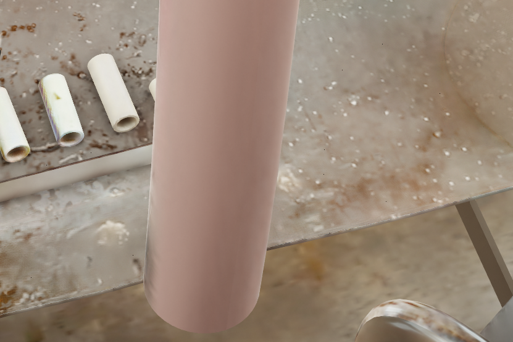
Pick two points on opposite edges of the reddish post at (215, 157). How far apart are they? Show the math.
True size ~ 8.7 cm
Edge pixels: (151, 154), (279, 161)
Size in the image = sqrt((279 - 151)**2 + (161 - 154)**2) = 128 px
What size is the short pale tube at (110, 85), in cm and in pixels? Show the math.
True size ~ 6.7 cm
Edge pixels: (97, 55), (129, 130)
Size in the image = sqrt((129 - 97)**2 + (130 - 55)**2) = 82 px
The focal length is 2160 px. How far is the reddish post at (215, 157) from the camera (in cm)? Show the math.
Distance from the camera = focal length * true size / size in the image = 2160 * 8.7 / 128 = 146.8 cm
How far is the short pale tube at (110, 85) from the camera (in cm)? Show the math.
Distance from the camera = focal length * true size / size in the image = 2160 * 6.7 / 82 = 176.5 cm
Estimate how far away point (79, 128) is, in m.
1.693
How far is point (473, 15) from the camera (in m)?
1.798
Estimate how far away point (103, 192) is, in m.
1.684
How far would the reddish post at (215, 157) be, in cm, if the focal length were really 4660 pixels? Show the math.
Distance from the camera = focal length * true size / size in the image = 4660 * 8.7 / 128 = 316.7 cm
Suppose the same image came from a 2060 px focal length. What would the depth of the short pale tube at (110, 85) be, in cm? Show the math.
Distance from the camera = focal length * true size / size in the image = 2060 * 6.7 / 82 = 168.3 cm
